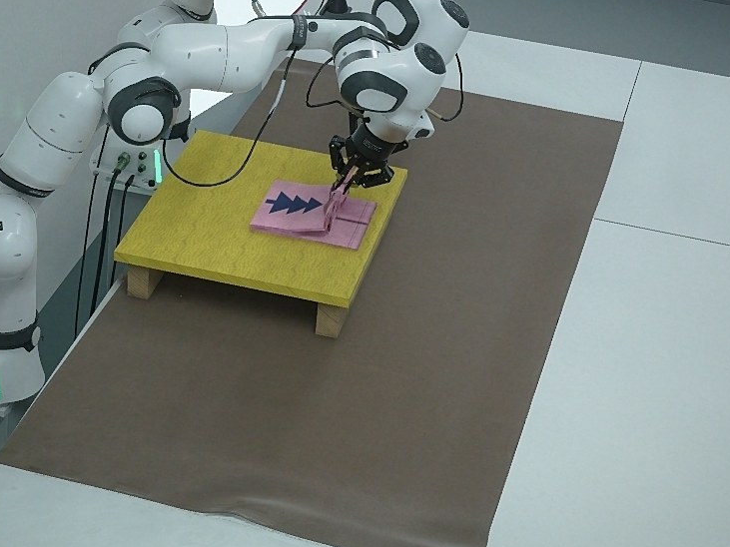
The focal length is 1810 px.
<question>How far back from the lens is the surface at column 227, row 188 (metres)? Leave out the unit.</question>
<answer>3.49</answer>
<question>Do you think the surface at column 241, row 488 or the surface at column 325, row 209 is closer to the camera?</question>
<answer>surface at column 241, row 488</answer>
<question>Along the viewing direction, how far away is the surface at column 338, row 66 (metres)? Leave out the unit.</question>
<answer>3.07</answer>
